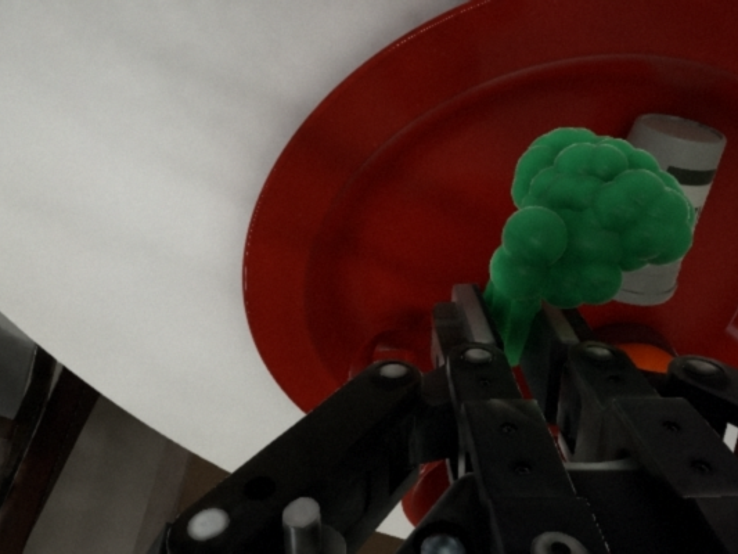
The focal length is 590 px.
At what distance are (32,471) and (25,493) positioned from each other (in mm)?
30

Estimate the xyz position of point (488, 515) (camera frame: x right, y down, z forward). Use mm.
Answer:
(16, 31, 77)

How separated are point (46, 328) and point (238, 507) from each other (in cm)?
24.4

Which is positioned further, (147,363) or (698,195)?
(147,363)

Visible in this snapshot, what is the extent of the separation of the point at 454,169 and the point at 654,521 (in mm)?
164

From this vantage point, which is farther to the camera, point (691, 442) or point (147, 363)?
point (147, 363)

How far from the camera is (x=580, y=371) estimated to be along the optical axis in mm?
117

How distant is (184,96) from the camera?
8.25 inches

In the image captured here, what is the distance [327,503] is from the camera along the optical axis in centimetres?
9.4

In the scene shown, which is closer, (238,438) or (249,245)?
(249,245)

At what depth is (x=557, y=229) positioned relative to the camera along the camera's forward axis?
0.406 feet

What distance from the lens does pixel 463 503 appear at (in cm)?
8.6

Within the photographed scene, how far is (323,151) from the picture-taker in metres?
0.20

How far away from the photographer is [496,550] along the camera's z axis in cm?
7.2

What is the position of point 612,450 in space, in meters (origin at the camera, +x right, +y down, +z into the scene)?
(0.041, 0.030, 0.101)

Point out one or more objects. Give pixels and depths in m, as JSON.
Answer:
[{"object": "toy broccoli", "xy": [565, 204], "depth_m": 0.128}]

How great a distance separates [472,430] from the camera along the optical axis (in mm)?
92

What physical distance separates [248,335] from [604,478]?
220 mm
